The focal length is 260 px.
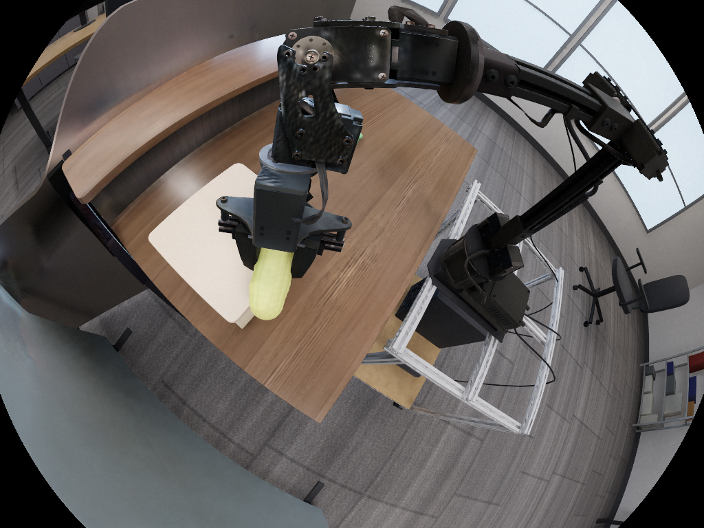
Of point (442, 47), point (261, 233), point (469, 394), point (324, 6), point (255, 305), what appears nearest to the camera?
point (442, 47)

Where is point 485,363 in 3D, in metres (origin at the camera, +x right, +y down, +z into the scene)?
(0.251, 0.188, 0.419)

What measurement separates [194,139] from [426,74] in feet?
2.106

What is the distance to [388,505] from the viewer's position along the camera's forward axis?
32.24 inches

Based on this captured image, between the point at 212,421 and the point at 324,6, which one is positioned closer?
the point at 324,6

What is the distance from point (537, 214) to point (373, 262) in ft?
0.862

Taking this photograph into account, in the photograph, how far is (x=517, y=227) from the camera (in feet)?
0.979

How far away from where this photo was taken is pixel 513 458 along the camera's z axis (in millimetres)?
1045

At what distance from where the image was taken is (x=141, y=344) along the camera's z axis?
0.804 meters

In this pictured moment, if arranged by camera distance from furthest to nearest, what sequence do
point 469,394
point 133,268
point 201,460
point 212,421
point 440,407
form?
1. point 440,407
2. point 212,421
3. point 201,460
4. point 469,394
5. point 133,268

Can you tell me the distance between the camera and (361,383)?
3.370 feet

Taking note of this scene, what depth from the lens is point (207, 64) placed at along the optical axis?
1.106 ft

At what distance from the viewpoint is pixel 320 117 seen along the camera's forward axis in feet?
0.357

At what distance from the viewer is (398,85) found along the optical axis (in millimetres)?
105

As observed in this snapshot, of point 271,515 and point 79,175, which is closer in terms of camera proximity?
point 79,175

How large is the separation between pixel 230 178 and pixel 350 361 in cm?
29.9

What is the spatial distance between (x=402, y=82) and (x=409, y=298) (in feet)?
2.984

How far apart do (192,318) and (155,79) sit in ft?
1.490

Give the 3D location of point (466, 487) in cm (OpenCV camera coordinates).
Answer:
(61.8, 120.7, 92.5)

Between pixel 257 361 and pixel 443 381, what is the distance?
318 millimetres

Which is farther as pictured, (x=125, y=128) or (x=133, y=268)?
(x=133, y=268)

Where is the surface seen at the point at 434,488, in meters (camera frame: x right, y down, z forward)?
(0.409, 1.116, 0.896)

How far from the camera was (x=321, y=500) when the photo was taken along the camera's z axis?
0.770 meters
